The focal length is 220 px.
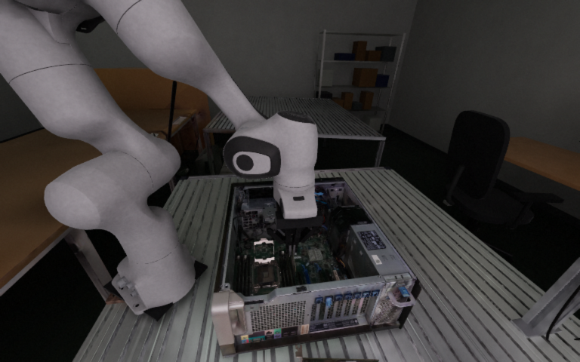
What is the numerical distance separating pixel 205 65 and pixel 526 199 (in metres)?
1.85

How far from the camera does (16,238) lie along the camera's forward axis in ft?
2.83

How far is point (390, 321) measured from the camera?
527 millimetres

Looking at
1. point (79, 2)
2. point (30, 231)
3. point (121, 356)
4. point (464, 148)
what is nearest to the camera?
point (79, 2)

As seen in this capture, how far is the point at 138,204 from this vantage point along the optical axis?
41.5 centimetres

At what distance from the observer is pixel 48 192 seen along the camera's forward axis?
33.1 centimetres

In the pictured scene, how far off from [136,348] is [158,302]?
93 mm

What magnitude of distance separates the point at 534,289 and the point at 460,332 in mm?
328

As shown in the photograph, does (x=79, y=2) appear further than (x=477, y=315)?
No

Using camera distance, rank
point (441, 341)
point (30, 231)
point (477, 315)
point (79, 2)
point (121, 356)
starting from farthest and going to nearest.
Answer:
point (30, 231) > point (477, 315) > point (441, 341) > point (121, 356) > point (79, 2)

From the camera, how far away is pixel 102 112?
0.38 meters

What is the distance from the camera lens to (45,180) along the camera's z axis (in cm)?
125.7

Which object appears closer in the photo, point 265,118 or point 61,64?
point 61,64

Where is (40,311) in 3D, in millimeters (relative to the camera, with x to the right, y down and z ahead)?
(-1537, 807, 1357)

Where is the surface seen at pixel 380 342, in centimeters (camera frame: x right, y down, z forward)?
(20.8, 37.2, 50.8)

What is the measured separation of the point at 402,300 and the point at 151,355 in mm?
561

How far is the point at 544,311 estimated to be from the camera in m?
0.52

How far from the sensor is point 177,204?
3.151 ft

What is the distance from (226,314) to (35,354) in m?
1.60

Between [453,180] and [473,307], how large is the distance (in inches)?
51.62

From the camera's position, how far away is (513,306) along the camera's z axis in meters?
0.59

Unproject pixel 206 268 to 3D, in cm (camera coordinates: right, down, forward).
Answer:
(-24.8, 26.1, 65.4)
